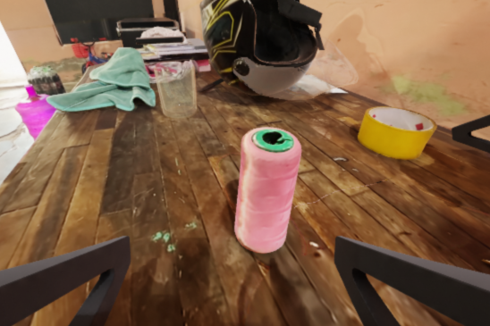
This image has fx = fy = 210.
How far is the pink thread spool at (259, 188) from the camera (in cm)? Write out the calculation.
Physical span: about 4.4 cm
Endpoints: (238, 187), (294, 192)
Span in pixels = sqrt((294 - 238)^2 + (192 - 187)^2) = 56 px
Depth = focal length * physical span / span in pixels = 210 * 4.4 / 56 = 16.5 cm
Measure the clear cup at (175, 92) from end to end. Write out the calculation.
Physical span: about 12.4 cm
Endpoints: (173, 62), (177, 118)
Span in pixels = sqrt((177 - 173)^2 + (118 - 62)^2) = 56 px
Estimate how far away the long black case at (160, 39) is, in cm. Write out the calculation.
Physical span: about 15.5 cm
Endpoints: (136, 41), (184, 39)
Span in pixels = sqrt((184 - 136)^2 + (41 - 39)^2) = 48 px
Depth = focal length * physical span / span in pixels = 210 * 15.5 / 48 = 67.8 cm
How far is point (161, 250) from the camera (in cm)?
20.6
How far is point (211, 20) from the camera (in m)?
0.400
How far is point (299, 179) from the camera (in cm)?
28.9
